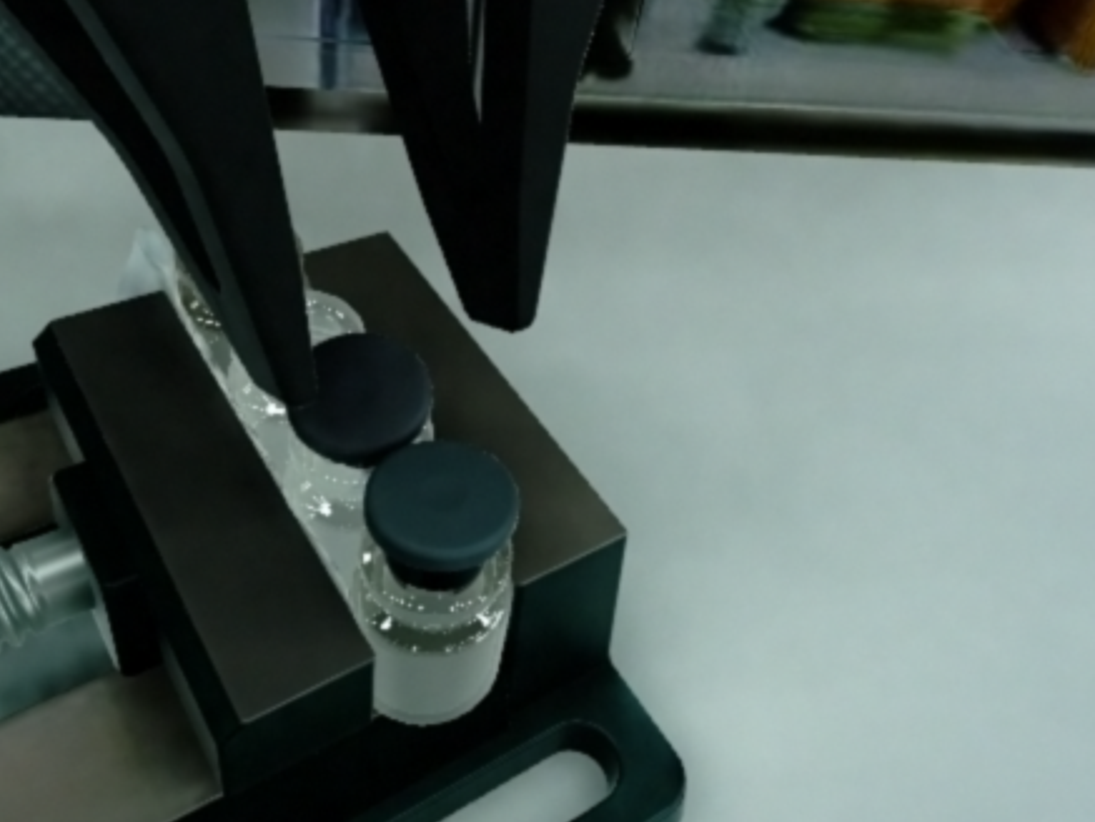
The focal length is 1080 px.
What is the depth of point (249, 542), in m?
0.146
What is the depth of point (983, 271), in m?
0.297
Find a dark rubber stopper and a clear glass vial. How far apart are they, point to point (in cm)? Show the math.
Dark rubber stopper: pixel (454, 509), depth ≈ 12.9 cm
Clear glass vial: pixel (422, 670), depth ≈ 13.9 cm
Difference across the image ≈ 2.3 cm
Depth difference = 13.9 - 12.9 = 1.0 cm
Total distance = √(difference across the image² + depth difference²) = √(2.3² + 1.0²) = 2.5 cm
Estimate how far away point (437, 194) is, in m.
0.144
